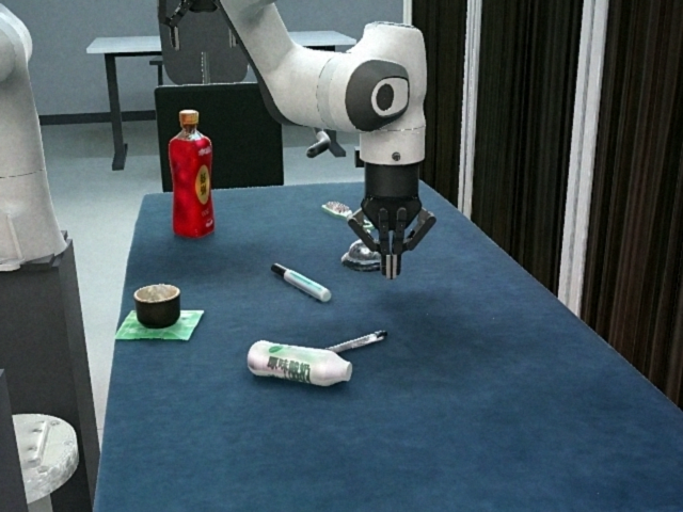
[request] Where along the depth axis is the red bottle at <191, 214>, counting from the camera? Use inches. Number only.
[reply] 56.1
[request] please estimate depth for the green packet at <180, 328>
Use inches. Number only.
[reply] 42.3
[request] The red bottle at <191, 214> is how far from the white bottle at <321, 362>? Use inches. Number only.
[reply] 23.4
[request] Report the depth value at the silver pen at <350, 345>. Use inches. Number only.
[reply] 40.0
[request] Depth reading at the small black cup at <159, 309>? Use inches. Number only.
[reply] 41.4
[request] Determine whether the white bottle at <321, 362> is located at a distance greater than 65 inches from the camera. (Y/N)
[reply] N
